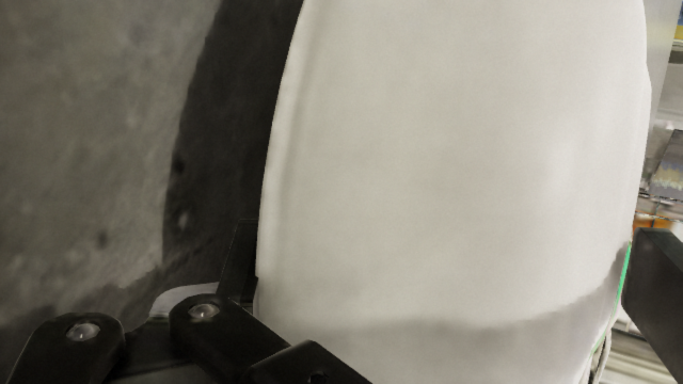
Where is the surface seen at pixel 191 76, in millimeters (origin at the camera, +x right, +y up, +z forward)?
(-30, 24, 138)

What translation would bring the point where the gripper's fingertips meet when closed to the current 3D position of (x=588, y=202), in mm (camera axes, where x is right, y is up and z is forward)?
(21, 10, -45)

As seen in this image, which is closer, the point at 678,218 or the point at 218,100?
the point at 218,100

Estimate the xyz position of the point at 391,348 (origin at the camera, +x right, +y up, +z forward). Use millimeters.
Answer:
(9, -30, 130)

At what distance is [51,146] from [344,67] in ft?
0.17

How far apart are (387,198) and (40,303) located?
63 millimetres

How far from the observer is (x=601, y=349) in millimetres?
1479

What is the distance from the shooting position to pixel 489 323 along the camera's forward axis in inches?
5.03

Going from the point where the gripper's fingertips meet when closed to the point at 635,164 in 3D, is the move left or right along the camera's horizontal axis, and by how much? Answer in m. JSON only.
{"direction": "right", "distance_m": 0.039}

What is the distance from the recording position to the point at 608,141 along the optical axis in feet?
0.43

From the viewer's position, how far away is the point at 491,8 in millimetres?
127

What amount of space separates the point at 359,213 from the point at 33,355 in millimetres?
57

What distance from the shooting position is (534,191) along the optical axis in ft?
0.40

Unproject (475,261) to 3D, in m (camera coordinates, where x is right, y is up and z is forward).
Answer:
(0.024, -0.013, 0.124)

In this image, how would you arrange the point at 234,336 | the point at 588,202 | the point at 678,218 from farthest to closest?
the point at 678,218 → the point at 588,202 → the point at 234,336

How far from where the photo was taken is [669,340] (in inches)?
5.58

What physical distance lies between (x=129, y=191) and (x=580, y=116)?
0.09 meters

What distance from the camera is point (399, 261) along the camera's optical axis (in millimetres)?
124

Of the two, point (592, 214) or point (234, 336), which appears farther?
point (592, 214)

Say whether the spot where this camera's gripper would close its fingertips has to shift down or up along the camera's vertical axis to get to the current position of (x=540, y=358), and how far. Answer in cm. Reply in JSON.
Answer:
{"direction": "down", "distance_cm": 2.2}

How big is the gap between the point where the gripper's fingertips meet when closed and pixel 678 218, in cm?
131.2

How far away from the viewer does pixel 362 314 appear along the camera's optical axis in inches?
5.03

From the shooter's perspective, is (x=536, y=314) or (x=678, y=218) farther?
(x=678, y=218)

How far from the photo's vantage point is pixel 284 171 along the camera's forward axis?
0.12 metres

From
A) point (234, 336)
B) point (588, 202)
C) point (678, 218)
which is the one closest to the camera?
point (234, 336)

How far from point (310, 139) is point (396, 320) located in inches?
1.48

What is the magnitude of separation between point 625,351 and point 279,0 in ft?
4.92
